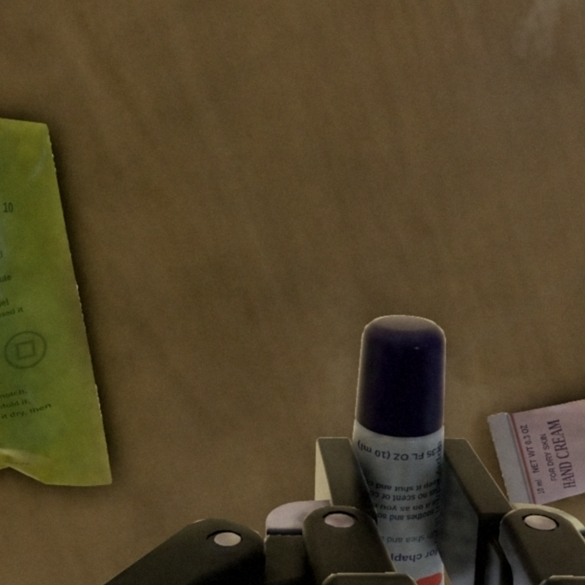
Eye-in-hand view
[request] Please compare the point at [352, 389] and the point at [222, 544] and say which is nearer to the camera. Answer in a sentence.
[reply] The point at [222, 544] is closer to the camera.
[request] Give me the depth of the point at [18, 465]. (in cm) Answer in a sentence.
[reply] It's 19.8 cm away.
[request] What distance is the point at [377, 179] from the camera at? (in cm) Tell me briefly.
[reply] Estimated at 19.9 cm.
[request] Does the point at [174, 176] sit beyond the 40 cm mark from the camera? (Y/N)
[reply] N
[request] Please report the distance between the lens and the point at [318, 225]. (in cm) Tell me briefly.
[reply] Depth: 20.0 cm.
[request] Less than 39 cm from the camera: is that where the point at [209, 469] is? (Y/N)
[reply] Y
